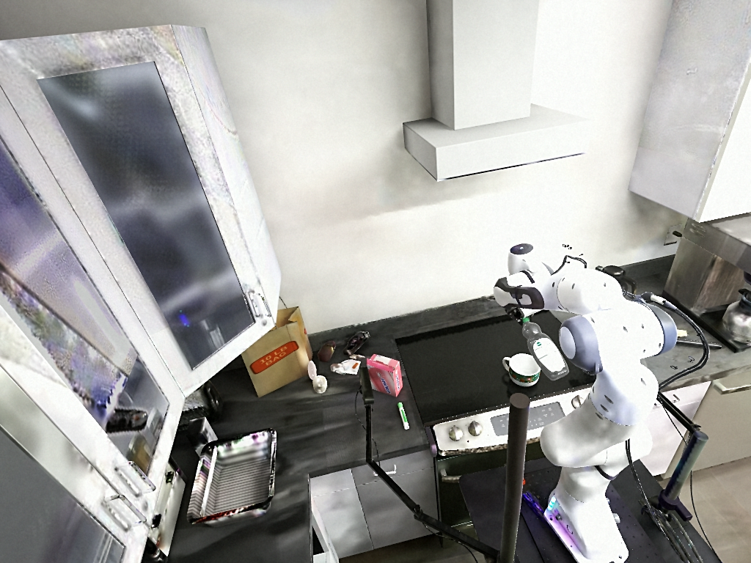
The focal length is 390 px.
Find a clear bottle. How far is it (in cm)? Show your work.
Position in the image: (541, 352)
Endpoints: (525, 322), (561, 377)
Span in the image = sqrt((561 - 525)^2 + (377 - 322)^2) = 66 px
Physical span: about 21.9 cm
Distance from the camera = focal length * physical span / span in the image = 390 * 21.9 / 66 = 129.4 cm
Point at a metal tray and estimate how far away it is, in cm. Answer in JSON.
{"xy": [248, 462], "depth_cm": 146.7}
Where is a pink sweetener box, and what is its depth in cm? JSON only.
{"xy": [386, 370], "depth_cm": 156.8}
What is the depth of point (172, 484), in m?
1.34
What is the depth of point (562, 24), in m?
1.39
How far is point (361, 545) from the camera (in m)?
1.80
